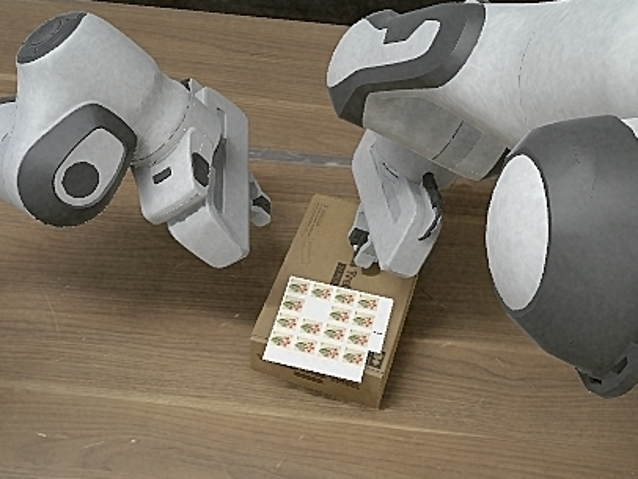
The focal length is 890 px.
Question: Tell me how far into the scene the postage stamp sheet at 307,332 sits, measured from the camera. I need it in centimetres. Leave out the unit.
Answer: 90.4

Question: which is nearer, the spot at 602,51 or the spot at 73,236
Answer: spot at 602,51

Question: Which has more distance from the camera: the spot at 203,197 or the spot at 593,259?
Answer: spot at 203,197

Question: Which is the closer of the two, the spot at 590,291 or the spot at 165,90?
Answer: spot at 590,291

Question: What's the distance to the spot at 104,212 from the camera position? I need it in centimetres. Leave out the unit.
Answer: 108.4

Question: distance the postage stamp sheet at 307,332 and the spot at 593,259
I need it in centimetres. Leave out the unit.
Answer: 58.9

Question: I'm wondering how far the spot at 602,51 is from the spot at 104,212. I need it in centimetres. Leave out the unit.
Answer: 77.3

